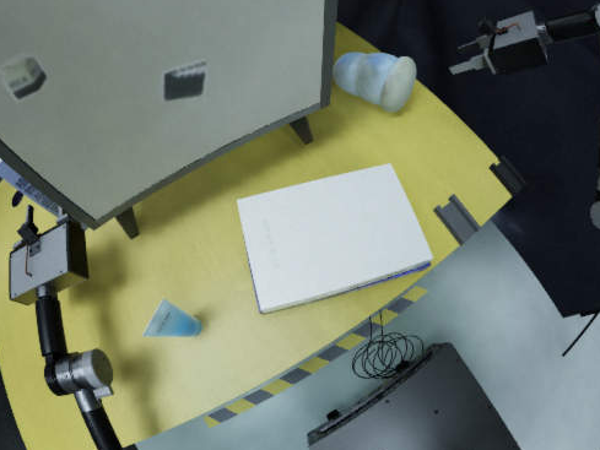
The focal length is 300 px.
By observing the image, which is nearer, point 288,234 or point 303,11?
point 303,11

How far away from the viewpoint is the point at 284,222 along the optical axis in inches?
16.22

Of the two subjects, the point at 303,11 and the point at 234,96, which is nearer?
the point at 303,11

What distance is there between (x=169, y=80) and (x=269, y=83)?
0.418 feet

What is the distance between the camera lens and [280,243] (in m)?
0.400

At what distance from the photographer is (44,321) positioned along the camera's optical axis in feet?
0.914

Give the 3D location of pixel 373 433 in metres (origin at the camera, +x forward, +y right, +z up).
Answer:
(0.646, 0.200, -0.567)

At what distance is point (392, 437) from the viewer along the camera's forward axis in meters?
0.638

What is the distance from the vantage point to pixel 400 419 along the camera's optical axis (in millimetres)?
657

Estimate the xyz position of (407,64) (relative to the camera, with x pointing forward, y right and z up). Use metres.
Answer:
(0.487, 0.210, 0.311)

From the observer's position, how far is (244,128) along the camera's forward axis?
0.381 metres

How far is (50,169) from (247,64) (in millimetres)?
253

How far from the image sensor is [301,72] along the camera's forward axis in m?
0.347

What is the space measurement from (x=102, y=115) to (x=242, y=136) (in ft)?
0.643

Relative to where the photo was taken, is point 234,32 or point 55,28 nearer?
point 55,28

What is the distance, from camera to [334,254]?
1.288ft

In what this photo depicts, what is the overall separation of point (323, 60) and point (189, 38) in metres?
0.185

